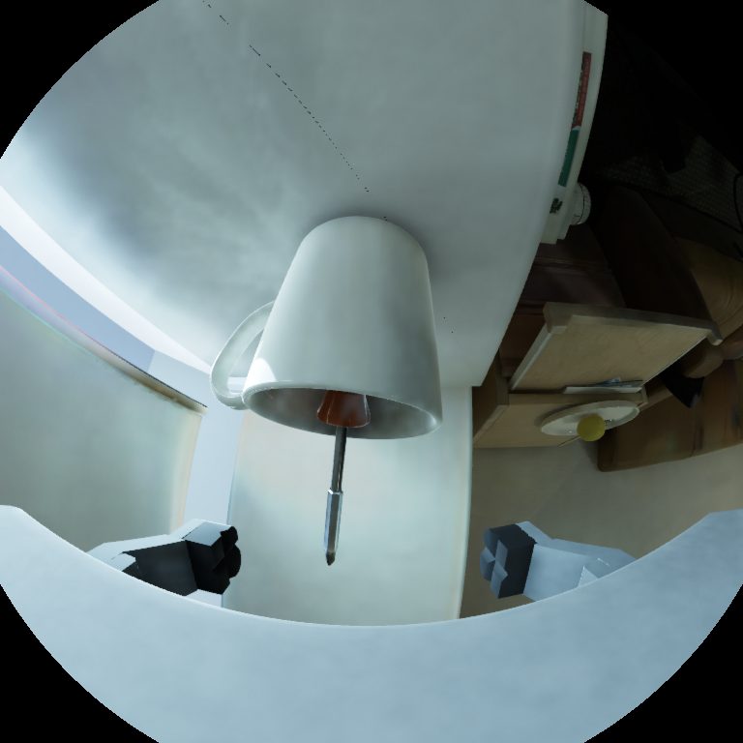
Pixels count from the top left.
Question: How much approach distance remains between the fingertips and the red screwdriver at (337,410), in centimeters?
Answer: 6.9 centimeters

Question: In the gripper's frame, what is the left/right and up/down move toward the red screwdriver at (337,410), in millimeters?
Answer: left 13 millimeters and up 41 millimeters

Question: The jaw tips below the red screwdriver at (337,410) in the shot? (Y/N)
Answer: Y

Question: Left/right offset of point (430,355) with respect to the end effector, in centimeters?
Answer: right 2.9 centimeters

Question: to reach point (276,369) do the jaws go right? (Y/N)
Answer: N

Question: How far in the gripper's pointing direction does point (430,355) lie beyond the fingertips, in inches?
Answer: 1.5 inches

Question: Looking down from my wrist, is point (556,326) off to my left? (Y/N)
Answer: N

